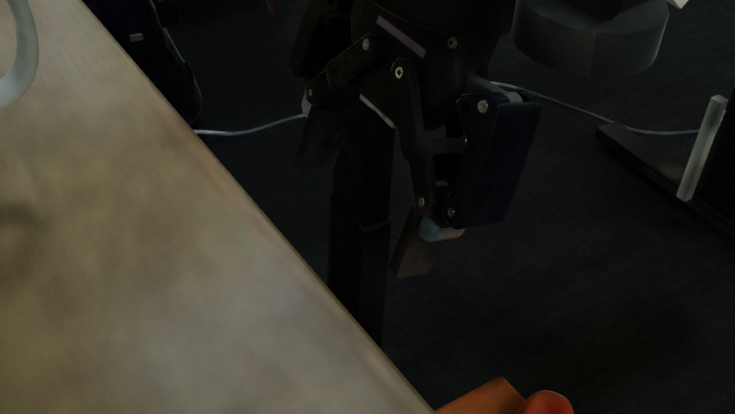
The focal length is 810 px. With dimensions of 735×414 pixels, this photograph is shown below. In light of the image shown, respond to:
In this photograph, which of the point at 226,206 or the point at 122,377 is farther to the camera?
the point at 226,206

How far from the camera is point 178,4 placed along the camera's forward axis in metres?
2.199

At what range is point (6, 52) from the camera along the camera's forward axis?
1.453 feet

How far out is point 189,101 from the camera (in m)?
1.633

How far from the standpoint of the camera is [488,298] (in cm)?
139.7

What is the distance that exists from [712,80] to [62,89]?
1900mm

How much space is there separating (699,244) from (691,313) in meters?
0.191

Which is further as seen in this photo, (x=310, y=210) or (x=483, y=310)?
(x=310, y=210)

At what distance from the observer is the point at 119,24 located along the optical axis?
4.935ft

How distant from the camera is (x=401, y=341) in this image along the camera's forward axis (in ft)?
4.312

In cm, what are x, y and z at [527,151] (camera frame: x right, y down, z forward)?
(6.7, -2.3, 33.8)

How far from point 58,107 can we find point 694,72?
1917mm

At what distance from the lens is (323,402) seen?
0.274 metres

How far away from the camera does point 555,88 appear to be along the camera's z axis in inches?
76.51

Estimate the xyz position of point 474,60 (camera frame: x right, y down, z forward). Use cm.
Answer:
(4.5, -6.1, 34.1)

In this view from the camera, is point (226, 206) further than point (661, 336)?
No

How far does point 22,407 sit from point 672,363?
3.976 ft
